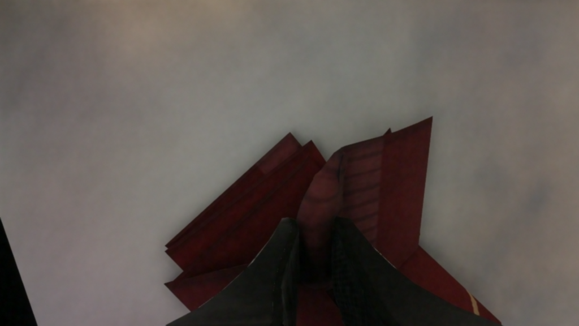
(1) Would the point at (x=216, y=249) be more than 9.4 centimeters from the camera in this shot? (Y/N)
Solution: Y.
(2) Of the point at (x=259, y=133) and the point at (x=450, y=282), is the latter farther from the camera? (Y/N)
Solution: Y.
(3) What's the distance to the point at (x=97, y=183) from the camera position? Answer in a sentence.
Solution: I'd estimate 15.0 centimeters.
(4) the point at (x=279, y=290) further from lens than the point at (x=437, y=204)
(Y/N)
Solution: N.
